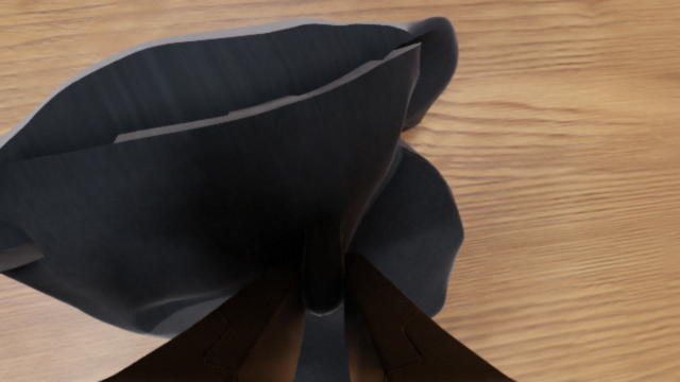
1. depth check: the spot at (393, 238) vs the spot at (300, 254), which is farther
The spot at (393, 238).
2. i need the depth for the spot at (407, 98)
10.8 centimetres.
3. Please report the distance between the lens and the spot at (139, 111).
9.3 centimetres.
